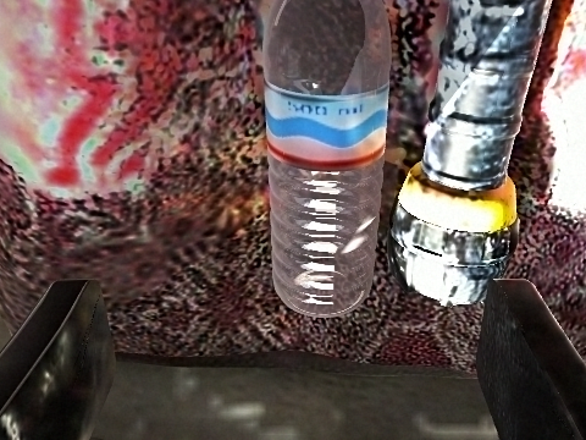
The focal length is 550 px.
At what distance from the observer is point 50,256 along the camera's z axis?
0.926ft

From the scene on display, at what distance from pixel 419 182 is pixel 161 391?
0.247m

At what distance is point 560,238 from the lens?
30.7 centimetres

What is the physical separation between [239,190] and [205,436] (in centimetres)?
18.9

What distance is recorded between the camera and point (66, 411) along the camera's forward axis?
8.1cm

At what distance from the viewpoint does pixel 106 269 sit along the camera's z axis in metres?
0.293

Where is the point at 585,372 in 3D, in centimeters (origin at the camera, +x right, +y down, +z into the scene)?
(3.8, 2.0, 7.1)

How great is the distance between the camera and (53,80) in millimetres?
221

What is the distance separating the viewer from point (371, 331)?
0.357 m

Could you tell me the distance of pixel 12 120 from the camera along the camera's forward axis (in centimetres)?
23.3

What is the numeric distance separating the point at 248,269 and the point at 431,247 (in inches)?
4.55

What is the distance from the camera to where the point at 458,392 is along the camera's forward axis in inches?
18.13

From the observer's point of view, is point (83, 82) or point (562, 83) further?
point (562, 83)

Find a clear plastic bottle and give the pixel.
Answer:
[313, 256]

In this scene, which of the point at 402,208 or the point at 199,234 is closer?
the point at 402,208

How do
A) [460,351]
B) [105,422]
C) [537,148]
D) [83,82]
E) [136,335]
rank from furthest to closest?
[105,422], [460,351], [136,335], [537,148], [83,82]

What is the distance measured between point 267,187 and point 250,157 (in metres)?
0.027

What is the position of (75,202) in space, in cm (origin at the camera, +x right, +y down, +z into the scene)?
(-10.1, -0.8, 26.1)
